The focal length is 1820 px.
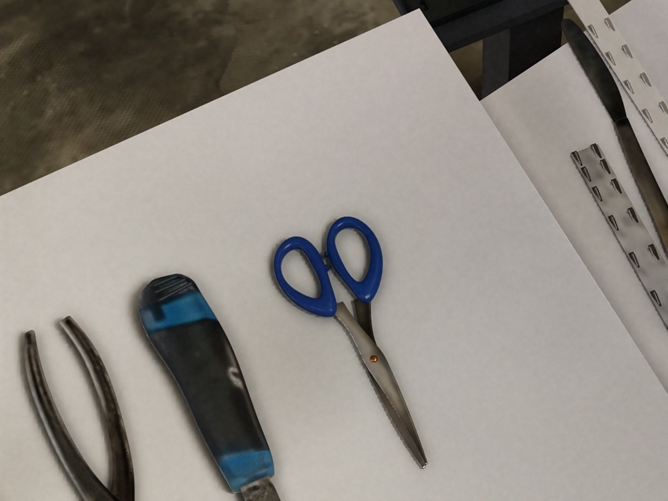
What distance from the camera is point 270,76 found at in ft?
3.92

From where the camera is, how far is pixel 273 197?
115.0 centimetres

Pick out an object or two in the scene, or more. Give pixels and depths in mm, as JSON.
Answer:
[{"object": "metal table knife", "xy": [610, 100], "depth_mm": 1187}, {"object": "blue scissors", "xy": [373, 352], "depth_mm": 1089}, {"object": "grey perforated metal strip", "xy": [636, 231], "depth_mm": 1140}, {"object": "dark metal pliers", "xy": [126, 481], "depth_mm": 1057}, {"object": "white perforated strip", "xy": [641, 97], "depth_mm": 1186}]

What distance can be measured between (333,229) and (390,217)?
0.04 m

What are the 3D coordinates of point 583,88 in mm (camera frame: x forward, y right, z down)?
(1195, 163, -106)

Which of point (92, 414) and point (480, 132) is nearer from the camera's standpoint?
point (92, 414)

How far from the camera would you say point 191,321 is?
3.577 feet

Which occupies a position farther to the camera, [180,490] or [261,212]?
[261,212]

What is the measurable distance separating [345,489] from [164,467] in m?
0.11

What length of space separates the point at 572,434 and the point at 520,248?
126mm

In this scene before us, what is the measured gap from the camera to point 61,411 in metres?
1.09

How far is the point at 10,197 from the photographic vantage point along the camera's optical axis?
116.3 centimetres

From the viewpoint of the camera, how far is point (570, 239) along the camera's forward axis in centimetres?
114.3

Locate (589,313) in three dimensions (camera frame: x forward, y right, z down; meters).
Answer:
(1.098, 0.154, 0.038)

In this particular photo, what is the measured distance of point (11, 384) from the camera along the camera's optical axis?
1101 mm

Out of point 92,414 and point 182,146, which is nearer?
point 92,414

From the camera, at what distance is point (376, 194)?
1146 millimetres

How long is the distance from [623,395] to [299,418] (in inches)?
7.54
